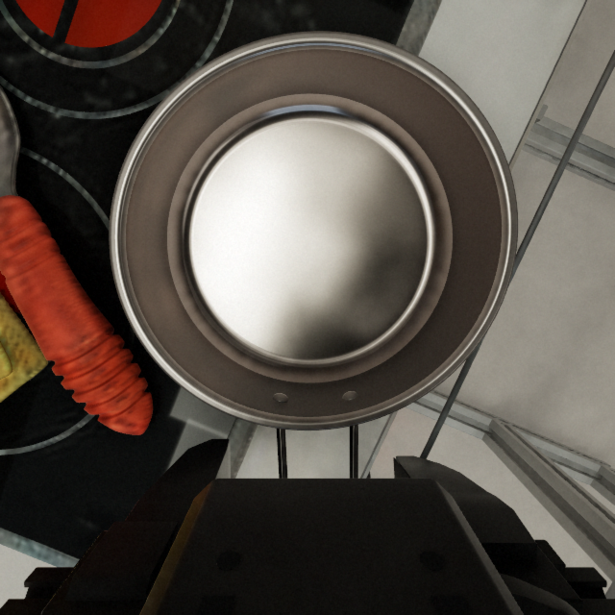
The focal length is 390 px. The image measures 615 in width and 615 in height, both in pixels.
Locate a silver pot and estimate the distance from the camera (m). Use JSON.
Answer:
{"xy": [325, 163], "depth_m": 0.120}

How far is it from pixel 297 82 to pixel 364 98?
19 mm

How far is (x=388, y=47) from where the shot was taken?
89 mm

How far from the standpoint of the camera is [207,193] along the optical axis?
120 millimetres

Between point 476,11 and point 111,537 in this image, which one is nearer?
point 111,537

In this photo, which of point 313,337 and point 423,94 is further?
point 313,337

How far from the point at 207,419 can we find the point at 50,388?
2.16 inches

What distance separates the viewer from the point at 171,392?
13.3 cm

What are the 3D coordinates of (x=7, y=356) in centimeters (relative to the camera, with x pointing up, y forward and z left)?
(-1.6, 12.6, 9.7)

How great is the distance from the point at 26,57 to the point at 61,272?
0.226 feet

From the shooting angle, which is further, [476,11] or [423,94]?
[476,11]

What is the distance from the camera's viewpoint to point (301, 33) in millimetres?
88

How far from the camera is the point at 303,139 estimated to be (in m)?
0.118

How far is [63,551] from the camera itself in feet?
0.464

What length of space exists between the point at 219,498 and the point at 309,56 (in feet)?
0.313

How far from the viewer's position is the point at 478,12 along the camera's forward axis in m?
0.120

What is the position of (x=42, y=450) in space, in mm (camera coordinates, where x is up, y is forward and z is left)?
(-50, 137, 93)

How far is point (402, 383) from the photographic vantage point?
106mm
